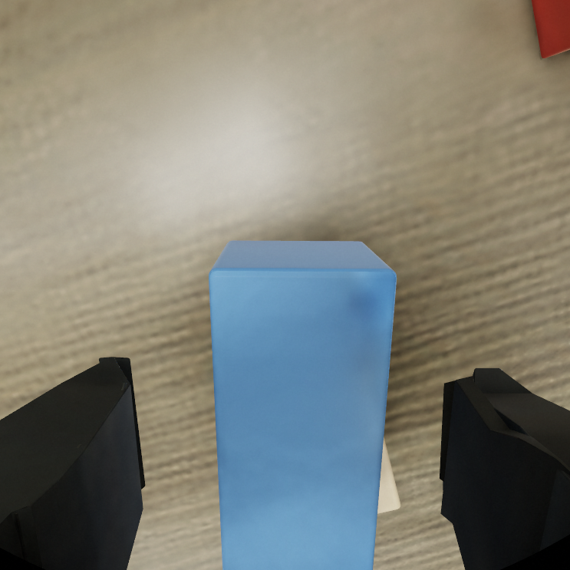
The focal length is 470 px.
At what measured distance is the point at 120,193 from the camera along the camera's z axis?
12.3cm

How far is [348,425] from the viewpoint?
0.249ft

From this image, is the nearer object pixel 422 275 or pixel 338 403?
pixel 338 403

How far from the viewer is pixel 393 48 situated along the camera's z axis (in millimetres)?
116

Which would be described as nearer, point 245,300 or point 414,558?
point 245,300

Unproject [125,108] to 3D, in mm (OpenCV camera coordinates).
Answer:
(-39, -43, 118)

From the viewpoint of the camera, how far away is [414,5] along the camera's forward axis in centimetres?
11.4

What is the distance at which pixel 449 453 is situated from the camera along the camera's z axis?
76 millimetres

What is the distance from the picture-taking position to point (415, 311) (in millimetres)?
132

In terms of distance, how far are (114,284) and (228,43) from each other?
0.220ft

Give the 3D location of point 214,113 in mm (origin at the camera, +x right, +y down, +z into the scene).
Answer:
(-17, -42, 118)

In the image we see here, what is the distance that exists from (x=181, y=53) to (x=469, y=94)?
70 millimetres

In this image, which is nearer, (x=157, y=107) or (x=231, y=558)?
(x=231, y=558)

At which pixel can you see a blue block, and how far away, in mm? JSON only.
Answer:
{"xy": [286, 522], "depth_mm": 81}

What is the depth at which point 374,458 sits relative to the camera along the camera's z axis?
0.255ft

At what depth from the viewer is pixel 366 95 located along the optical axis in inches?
4.65

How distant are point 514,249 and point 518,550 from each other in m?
0.092
